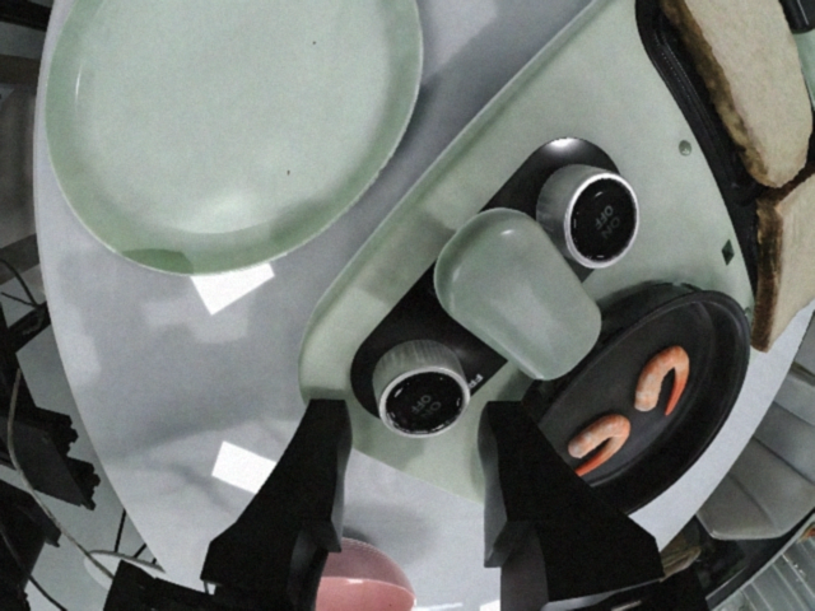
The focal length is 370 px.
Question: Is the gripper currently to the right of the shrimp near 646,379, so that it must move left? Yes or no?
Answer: no

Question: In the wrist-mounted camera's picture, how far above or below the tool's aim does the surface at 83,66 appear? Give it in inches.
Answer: Nudge it 5.9 inches up.

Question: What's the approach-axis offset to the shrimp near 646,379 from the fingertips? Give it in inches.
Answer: 1.3 inches or so.

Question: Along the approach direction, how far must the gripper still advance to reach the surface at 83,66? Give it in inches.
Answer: Approximately 2.5 inches.

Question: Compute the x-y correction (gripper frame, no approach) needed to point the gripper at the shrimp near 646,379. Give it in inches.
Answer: Go 4.9 inches right and 0.7 inches down.

